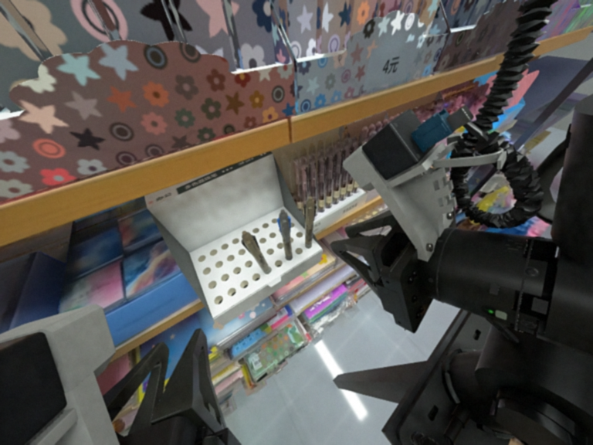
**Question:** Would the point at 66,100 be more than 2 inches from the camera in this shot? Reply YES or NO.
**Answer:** YES

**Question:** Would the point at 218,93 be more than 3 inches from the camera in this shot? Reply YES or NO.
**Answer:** YES

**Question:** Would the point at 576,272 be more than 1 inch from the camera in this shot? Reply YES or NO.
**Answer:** YES

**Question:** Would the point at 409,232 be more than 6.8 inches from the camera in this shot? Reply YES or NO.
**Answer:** NO

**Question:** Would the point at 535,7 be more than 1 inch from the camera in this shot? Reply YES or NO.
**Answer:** YES

